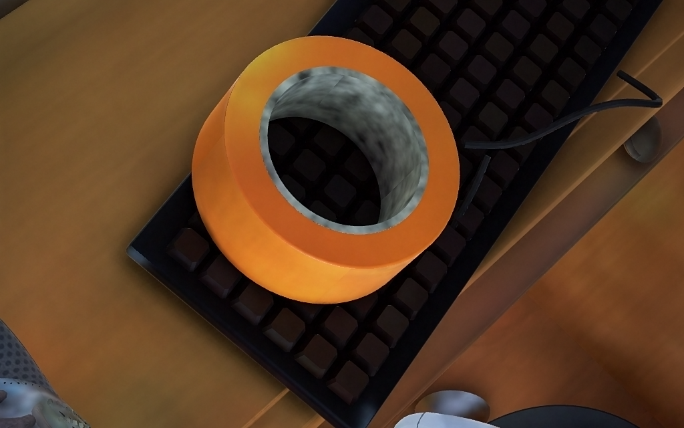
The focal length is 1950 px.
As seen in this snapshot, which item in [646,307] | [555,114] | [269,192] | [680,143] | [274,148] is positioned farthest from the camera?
[646,307]

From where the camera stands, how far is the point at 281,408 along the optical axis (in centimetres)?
91.8

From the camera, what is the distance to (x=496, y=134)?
1.001m

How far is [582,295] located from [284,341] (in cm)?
59.5

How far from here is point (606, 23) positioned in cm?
105.7

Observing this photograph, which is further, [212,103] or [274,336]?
[212,103]

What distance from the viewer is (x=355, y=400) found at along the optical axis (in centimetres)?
91.3

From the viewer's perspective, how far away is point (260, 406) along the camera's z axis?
91.0 cm

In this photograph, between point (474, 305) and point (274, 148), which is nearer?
point (274, 148)

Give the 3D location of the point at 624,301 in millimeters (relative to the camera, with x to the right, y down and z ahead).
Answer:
(208, 65, 1436)

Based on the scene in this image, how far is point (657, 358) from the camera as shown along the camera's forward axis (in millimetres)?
1450

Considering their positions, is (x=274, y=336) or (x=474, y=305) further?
(x=474, y=305)

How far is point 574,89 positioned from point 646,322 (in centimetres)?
43.7

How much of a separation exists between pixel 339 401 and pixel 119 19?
0.736 ft

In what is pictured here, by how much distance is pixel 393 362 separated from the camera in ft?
3.055

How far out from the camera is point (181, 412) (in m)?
0.896

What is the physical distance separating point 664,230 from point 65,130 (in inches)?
21.95

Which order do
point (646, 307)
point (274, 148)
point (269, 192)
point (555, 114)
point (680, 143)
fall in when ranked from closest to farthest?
point (269, 192)
point (274, 148)
point (555, 114)
point (680, 143)
point (646, 307)

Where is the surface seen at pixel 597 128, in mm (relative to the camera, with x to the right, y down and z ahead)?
(138, -46, 1055)

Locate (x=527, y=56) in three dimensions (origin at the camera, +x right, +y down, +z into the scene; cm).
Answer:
(9.8, -8.3, 103.3)

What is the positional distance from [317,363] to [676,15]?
33.5 centimetres

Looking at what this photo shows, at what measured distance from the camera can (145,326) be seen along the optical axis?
0.908 m

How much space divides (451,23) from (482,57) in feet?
0.080
